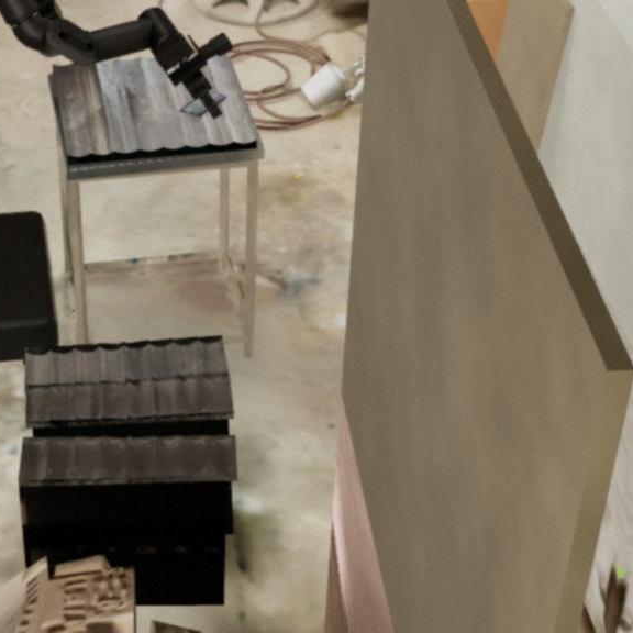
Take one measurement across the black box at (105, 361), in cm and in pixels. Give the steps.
Physical size ≈ 48.5 cm
Opposite edges: (25, 370), (223, 350)
Size in pixels = √((223 - 25)² + (370 - 350)²) = 199 px
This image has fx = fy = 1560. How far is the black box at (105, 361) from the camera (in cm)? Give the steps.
Depth = focal length × physical size / size in pixels = 1560 × 48.5 / 199 = 380.2 cm
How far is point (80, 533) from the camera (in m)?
3.57
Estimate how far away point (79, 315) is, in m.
4.27
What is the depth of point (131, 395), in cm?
368.4
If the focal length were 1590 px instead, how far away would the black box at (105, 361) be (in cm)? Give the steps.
Depth = focal length × physical size / size in pixels = 1590 × 48.5 / 199 = 387.5 cm
